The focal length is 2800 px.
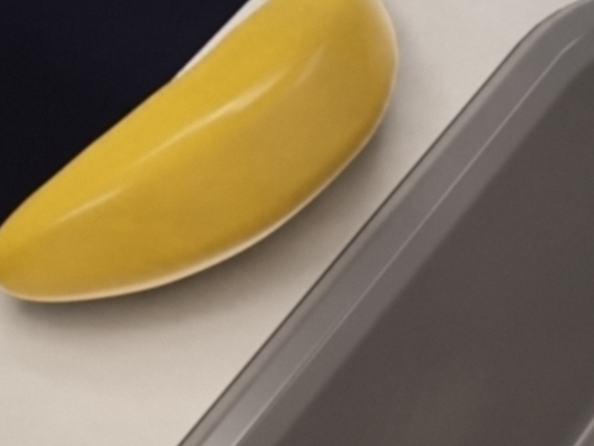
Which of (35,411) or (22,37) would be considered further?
(22,37)

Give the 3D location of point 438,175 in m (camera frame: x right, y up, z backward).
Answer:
(0.026, 0.009, -0.523)

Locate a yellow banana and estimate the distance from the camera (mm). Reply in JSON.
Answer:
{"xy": [313, 95], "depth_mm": 501}

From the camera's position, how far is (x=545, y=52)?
549mm

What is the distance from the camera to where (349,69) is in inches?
20.04

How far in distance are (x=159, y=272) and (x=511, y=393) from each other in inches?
3.32

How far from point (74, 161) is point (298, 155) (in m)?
0.040

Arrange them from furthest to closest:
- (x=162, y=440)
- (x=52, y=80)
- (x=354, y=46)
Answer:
(x=52, y=80) → (x=354, y=46) → (x=162, y=440)

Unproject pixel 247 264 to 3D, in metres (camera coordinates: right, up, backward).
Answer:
(-0.009, -0.008, -0.511)

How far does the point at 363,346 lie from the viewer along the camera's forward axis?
0.498 m

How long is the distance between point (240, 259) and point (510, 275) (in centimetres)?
5.6

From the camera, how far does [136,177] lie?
48.6 centimetres

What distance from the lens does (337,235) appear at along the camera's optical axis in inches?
20.37

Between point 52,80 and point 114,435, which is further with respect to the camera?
point 52,80

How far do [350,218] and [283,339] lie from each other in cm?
3.8

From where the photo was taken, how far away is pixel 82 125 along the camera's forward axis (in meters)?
1.309

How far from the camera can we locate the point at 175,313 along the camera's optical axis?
1.646ft

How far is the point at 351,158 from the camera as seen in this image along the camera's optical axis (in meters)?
0.511
